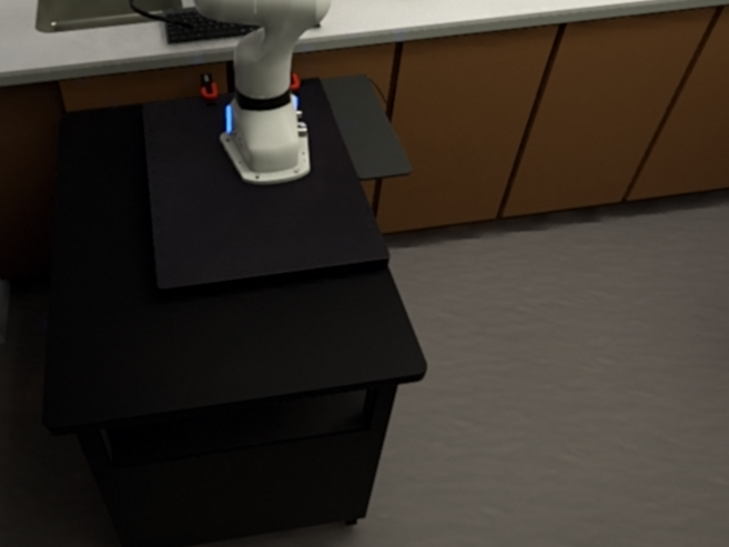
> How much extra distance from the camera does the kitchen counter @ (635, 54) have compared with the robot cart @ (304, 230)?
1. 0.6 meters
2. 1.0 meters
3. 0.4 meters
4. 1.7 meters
1.
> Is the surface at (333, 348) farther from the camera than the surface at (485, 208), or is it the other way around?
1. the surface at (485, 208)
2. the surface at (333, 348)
1.
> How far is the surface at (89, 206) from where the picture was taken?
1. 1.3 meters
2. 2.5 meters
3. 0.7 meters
1.
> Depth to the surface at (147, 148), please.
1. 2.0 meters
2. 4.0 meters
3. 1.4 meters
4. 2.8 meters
3.
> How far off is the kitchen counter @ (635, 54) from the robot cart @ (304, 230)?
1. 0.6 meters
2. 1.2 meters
2.
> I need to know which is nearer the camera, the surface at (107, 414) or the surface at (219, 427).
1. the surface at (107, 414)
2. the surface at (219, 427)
1.
